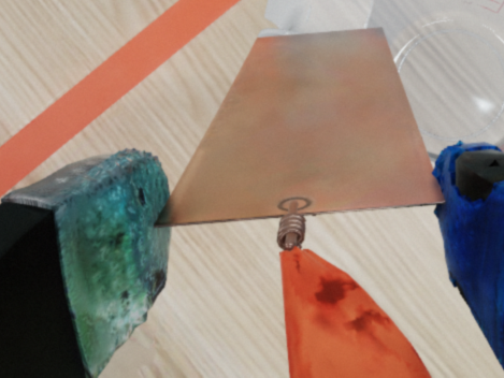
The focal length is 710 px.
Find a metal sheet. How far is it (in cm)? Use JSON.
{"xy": [281, 108], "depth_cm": 16.2}
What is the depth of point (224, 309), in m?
0.349
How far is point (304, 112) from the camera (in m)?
0.158
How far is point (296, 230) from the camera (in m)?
0.099
